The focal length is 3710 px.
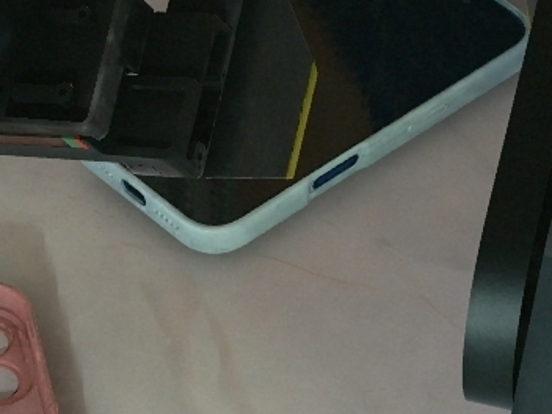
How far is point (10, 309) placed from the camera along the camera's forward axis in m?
1.146

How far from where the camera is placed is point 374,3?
4.068 feet

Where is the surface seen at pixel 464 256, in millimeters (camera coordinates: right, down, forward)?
(59, 16, 1170)

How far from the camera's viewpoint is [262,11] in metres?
1.019

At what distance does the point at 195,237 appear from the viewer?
1164 millimetres

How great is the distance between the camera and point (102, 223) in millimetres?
1179

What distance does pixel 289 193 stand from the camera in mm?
1173

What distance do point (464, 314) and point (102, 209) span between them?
0.123m

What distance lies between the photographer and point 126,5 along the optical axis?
996 mm

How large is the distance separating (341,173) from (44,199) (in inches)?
3.75

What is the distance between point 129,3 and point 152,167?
4.4 cm

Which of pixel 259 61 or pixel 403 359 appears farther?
pixel 403 359

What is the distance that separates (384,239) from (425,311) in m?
0.034

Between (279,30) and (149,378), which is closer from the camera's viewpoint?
(279,30)

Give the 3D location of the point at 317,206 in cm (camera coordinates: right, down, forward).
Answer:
(1.3, 0.0, 118.5)

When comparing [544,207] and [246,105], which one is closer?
[544,207]

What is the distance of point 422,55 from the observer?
1.221 metres
